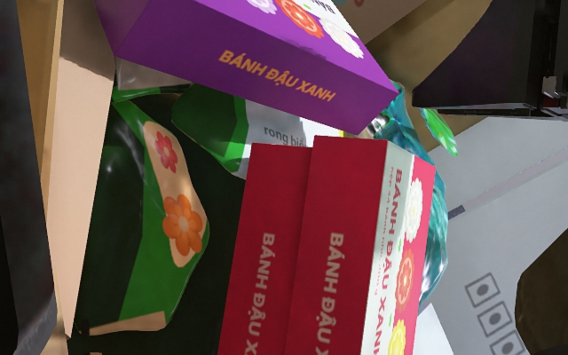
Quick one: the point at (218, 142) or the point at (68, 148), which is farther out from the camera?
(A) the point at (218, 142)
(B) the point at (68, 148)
(A)
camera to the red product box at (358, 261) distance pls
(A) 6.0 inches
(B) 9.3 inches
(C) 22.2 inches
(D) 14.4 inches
(D)
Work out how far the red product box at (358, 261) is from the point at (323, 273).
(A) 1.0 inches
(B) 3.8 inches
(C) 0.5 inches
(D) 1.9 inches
(A)
